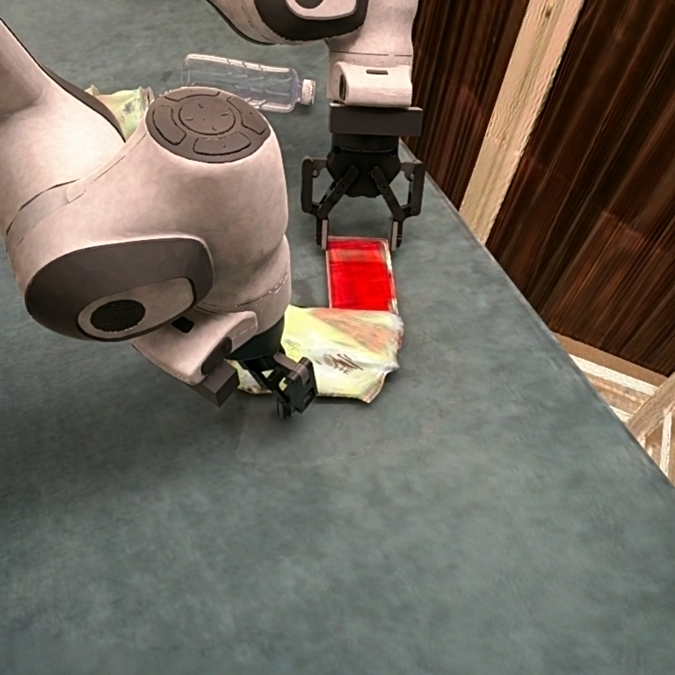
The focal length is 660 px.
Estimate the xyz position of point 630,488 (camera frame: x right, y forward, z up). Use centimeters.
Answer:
(28.6, 64.6, -14.7)

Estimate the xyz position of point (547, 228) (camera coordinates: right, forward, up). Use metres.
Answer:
(0.386, 1.216, 0.201)

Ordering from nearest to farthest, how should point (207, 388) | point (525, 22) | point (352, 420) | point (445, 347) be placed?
point (207, 388)
point (352, 420)
point (445, 347)
point (525, 22)

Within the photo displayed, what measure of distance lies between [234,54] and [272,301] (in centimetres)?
66.5

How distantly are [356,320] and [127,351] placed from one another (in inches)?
9.41

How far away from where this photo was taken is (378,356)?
2.226ft

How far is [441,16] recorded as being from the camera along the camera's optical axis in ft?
3.83

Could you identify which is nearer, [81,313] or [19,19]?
[81,313]

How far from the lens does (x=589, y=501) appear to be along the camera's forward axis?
2.079 feet

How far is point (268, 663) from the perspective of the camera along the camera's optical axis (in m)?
0.53

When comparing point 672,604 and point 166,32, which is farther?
point 166,32

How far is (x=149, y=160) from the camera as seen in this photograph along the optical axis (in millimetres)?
367

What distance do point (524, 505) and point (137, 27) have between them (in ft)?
2.93

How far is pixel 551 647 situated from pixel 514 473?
6.12 inches

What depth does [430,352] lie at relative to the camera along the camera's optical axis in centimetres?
71.7

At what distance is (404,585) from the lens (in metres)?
0.57

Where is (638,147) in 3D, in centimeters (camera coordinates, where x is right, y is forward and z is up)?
(46.4, 102.2, 29.3)

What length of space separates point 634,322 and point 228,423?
931mm

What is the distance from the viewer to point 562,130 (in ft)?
3.51

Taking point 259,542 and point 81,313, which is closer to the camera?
point 81,313

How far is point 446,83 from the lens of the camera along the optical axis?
4.011ft

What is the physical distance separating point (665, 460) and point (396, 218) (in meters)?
0.88

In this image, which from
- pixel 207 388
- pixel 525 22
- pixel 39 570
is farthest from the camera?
pixel 525 22
